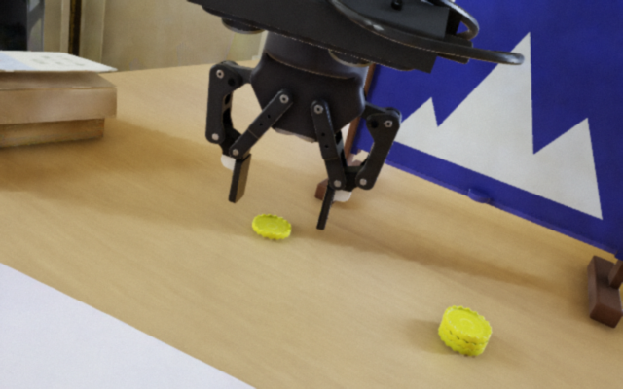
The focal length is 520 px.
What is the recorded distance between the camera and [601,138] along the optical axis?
421mm

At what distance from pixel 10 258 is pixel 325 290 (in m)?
0.204

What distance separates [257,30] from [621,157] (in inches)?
12.39

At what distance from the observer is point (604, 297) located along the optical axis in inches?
16.83

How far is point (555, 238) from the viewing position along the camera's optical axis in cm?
55.8

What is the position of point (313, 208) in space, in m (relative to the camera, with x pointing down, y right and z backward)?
(0.013, 0.002, -0.483)

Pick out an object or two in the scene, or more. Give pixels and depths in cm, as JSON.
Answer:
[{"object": "light brown block", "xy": [51, 94], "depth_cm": 43.8}, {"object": "yellow disc", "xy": [278, 229], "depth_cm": 42.3}]

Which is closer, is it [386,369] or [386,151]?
[386,369]

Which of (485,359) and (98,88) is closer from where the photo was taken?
(485,359)

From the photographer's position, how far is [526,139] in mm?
445

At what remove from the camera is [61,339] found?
10.65 inches

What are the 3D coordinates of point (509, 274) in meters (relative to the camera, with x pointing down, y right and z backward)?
(0.071, 0.175, -0.458)

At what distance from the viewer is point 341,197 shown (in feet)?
1.294

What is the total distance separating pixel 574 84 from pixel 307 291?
271 millimetres

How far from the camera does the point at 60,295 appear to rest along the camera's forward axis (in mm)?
299

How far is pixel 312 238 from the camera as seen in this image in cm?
43.2

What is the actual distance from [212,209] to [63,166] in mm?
132

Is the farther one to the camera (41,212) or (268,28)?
(41,212)
